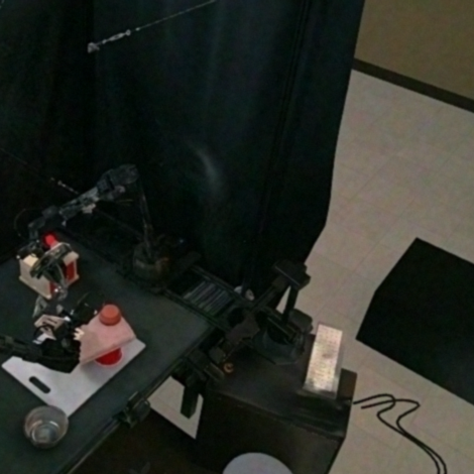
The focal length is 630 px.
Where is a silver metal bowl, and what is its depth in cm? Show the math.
Location: (42, 418)
Endpoints: (30, 441), (61, 410)
Apparent size = √((61 - 30)² + (441 - 410)²) = 44 px
Physical size ≈ 11.9 cm
Depth = focal length · physical size / apparent size = 630 · 11.9 / 44 = 170.4 cm
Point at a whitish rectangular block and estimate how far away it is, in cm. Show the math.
Location: (332, 339)
Endpoints: (310, 356), (341, 363)
Apparent size = √((341 - 310)² + (363 - 356)²) = 32 px
Physical size ≈ 11.4 cm
Depth = focal length · physical size / apparent size = 630 · 11.4 / 32 = 224.4 cm
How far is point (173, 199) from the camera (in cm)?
227.9
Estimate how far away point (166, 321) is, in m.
2.10
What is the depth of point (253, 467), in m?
2.03
